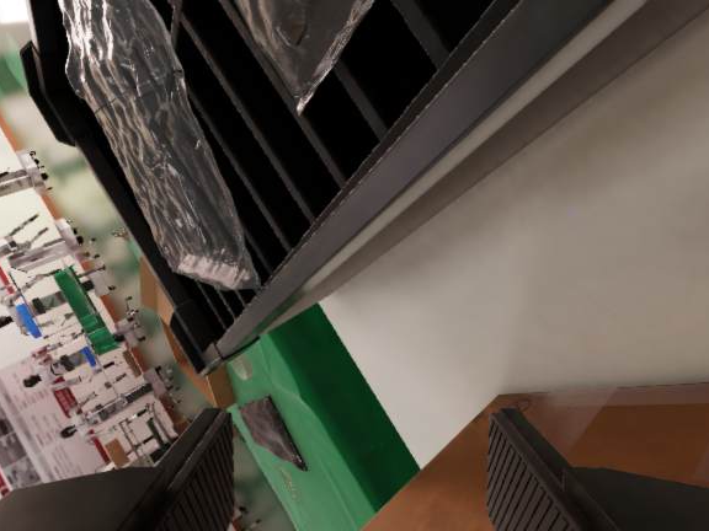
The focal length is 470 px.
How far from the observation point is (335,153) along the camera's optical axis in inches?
8.16

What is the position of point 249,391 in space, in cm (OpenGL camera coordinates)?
(-23.8, -28.4, -106.2)

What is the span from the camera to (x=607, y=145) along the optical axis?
239 mm

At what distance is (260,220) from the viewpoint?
31.0 centimetres

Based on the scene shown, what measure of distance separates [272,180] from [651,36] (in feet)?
0.633

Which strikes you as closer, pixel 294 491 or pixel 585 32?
pixel 585 32

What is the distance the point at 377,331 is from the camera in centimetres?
48.0

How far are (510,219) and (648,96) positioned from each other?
104 mm

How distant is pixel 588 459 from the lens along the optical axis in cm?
24.3

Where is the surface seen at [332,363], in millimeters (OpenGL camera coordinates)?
(-39, -174, -839)

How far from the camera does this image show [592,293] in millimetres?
281

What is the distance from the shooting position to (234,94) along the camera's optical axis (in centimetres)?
24.3

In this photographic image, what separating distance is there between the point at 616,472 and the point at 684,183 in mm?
215

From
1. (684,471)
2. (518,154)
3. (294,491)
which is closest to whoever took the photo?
(684,471)

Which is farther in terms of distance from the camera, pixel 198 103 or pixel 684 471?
pixel 198 103

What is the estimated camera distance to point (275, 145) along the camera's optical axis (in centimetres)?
24.2

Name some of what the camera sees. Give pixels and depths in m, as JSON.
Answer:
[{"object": "wrapped pack", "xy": [265, 435], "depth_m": 1.076}, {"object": "plastic package", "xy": [100, 68], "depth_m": 0.280}]

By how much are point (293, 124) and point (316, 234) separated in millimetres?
87
